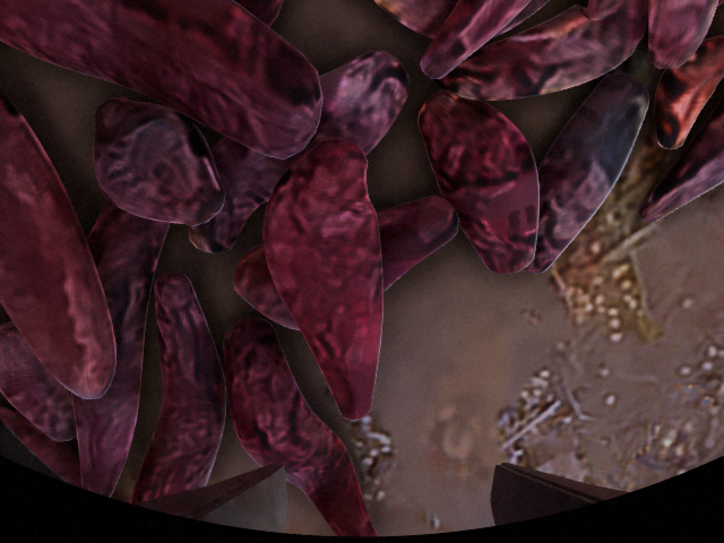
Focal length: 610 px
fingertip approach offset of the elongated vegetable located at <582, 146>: 9.2 cm
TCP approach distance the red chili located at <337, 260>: 6.9 cm
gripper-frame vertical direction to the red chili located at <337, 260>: up
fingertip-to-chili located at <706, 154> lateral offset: 10.2 cm to the right
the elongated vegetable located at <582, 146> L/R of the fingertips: right
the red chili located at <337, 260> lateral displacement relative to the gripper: 1.3 cm to the left
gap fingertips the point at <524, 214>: 9.8 cm
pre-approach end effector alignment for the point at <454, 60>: 2.0 cm to the right / 7.0 cm up
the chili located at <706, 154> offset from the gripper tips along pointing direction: 9.3 cm
